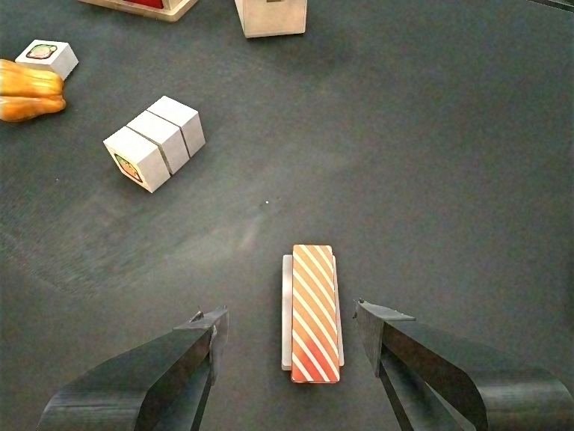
point (317, 343) depth (from camera) (inches):
6.9
point (170, 206)/point (89, 331) farther from lens:
point (170, 206)
depth of point (48, 295) (inches):
8.6
